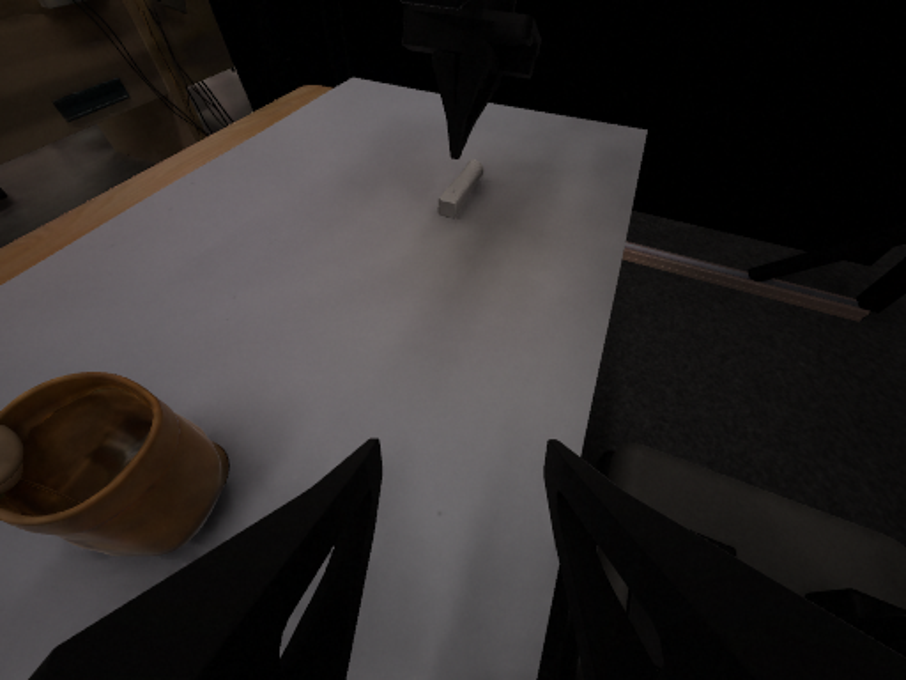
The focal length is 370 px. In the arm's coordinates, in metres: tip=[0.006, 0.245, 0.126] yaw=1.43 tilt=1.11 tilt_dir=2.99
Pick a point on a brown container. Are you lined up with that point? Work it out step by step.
Brown container: pixel (92, 491)
Where the gripper would land, going straight down: (454, 534)
Offset right in the picture ≈ -0.202 m
Offset up in the picture ≈ 0.017 m
Picture right, in the arm's axes = (cos(yaw), sin(yaw)) = (cos(1.43), sin(1.43)) = (0.140, 0.990)
Picture up, in the arm's axes = (-sin(yaw), cos(yaw)) = (-0.990, 0.140)
Move = offset right * picture right + offset up * picture up = -0.202 * (0.140, 0.990) + 0.017 * (-0.990, 0.140) = (-0.045, -0.198) m
New position = tip + move = (0.006, 0.245) + (-0.045, -0.198) = (-0.039, 0.047) m
Length of the move = sqrt((-0.045)^2 + (-0.198)^2) = 0.203 m
Lined up (within 0.02 m)? 0.203 >= 0.02, so no
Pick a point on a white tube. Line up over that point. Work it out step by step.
White tube: pixel (457, 199)
Where the gripper would land, going straight down: (454, 534)
Offset right in the picture ≈ 0.001 m
Offset up in the picture ≈ 0.309 m
Picture right, in the arm's axes = (cos(yaw), sin(yaw)) = (cos(1.43), sin(1.43)) = (0.140, 0.990)
Picture up, in the arm's axes = (-sin(yaw), cos(yaw)) = (-0.990, 0.140)
Move = offset right * picture right + offset up * picture up = 0.001 * (0.140, 0.990) + 0.309 * (-0.990, 0.140) = (-0.306, 0.044) m
New position = tip + move = (0.006, 0.245) + (-0.306, 0.044) = (-0.300, 0.289) m
Length of the move = sqrt((-0.306)^2 + 0.044^2) = 0.309 m
Already lined up (within 0.02 m)? 0.309 >= 0.02, so no
